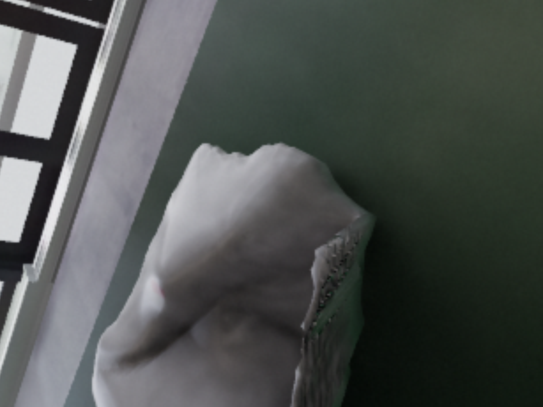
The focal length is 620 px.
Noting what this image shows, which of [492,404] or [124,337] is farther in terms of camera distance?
[124,337]

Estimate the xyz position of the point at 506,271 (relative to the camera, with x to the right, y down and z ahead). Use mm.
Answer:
(79, 23, 224)

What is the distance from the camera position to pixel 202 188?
0.27 meters

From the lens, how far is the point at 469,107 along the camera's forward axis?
0.795 ft

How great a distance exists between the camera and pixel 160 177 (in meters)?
0.44

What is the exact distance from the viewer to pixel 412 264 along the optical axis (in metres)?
0.26

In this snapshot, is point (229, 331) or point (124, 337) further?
point (124, 337)

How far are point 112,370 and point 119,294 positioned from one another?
0.20 meters

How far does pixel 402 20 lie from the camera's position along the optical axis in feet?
0.90

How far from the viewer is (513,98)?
8.99 inches

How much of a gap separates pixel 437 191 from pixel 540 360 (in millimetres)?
69

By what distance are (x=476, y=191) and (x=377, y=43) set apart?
8.7 cm

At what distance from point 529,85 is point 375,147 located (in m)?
0.07

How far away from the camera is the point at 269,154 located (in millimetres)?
241

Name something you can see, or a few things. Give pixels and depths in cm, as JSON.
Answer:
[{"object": "small white package", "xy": [259, 292], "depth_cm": 22.5}]

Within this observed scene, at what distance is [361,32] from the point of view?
293mm

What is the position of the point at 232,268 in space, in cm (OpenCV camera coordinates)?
(-1.4, 2.2, 21.4)

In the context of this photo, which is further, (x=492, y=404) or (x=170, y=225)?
(x=170, y=225)
